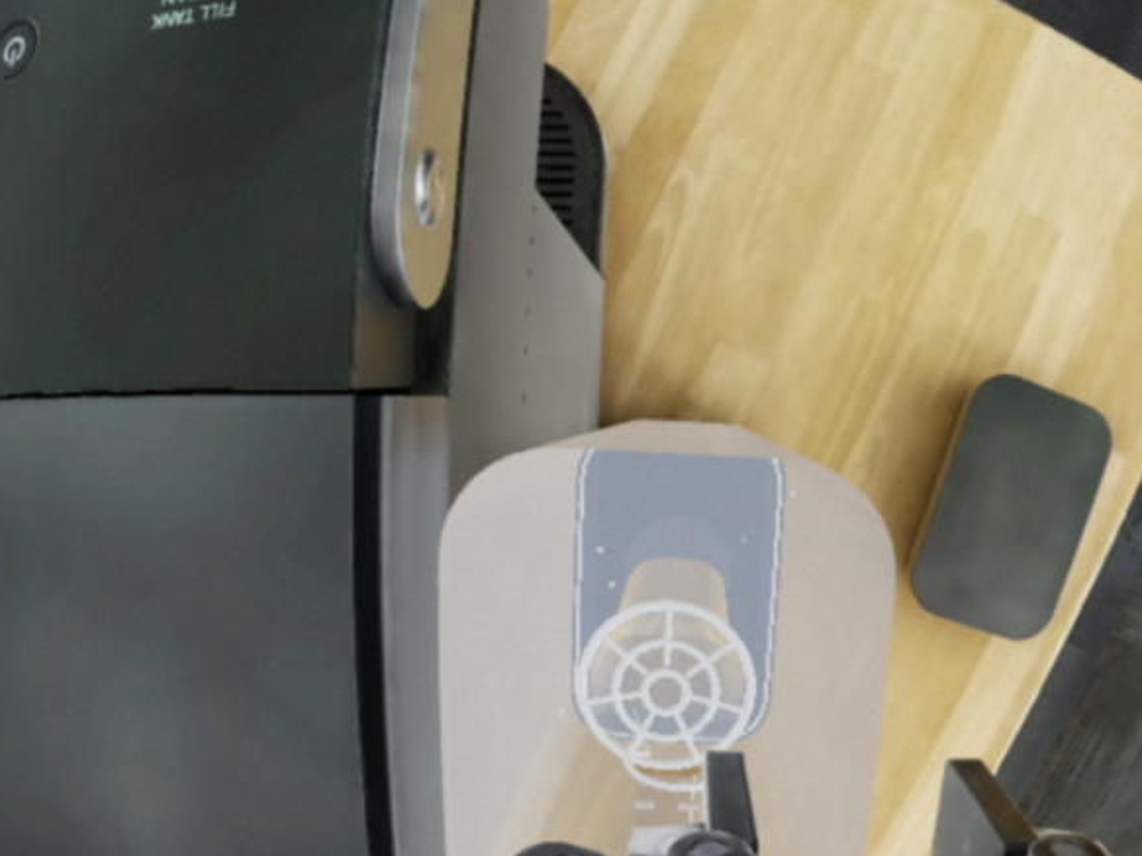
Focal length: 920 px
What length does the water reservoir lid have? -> 120 mm
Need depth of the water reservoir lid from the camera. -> 412 mm
